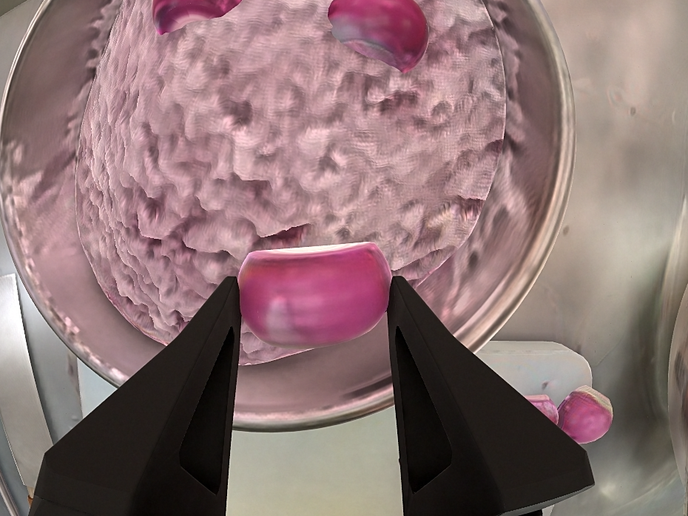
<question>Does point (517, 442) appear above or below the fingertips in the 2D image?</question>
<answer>below</answer>
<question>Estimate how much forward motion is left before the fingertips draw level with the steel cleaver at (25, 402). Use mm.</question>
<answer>28</answer>
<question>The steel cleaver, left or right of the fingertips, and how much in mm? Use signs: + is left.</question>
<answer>+295</answer>
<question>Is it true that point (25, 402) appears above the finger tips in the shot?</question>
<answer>no</answer>
